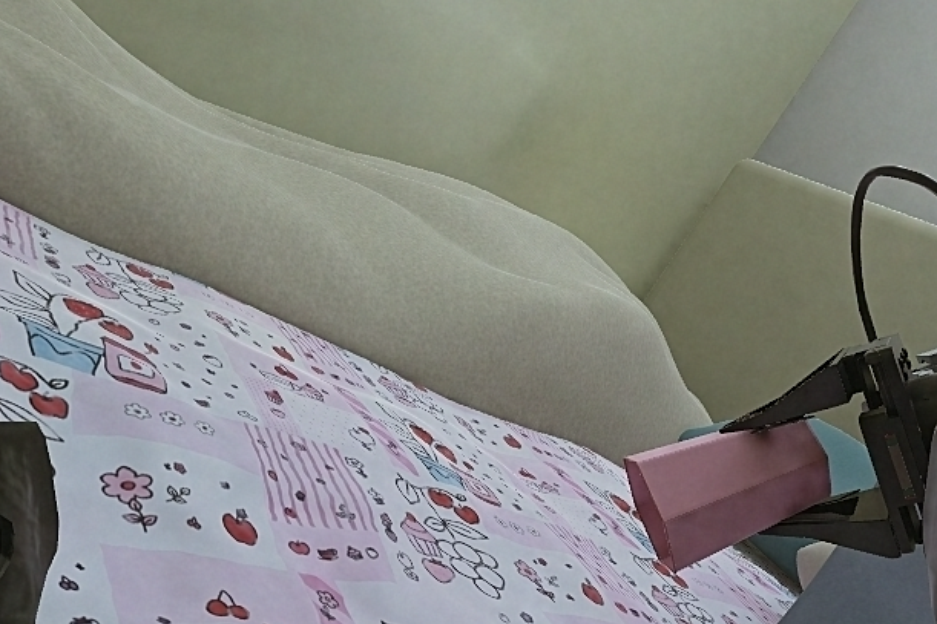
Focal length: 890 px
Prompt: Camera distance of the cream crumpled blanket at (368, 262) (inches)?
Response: Roughly 43.1 inches from the viewpoint.

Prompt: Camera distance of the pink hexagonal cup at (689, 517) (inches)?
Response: Roughly 18.1 inches from the viewpoint.

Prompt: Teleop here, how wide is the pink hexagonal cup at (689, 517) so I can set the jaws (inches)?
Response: My estimate is 2.3 inches.

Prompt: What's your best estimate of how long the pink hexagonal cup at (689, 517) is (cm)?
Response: My estimate is 11.2 centimetres.

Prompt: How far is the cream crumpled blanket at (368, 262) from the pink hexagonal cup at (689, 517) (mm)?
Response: ~724 millimetres

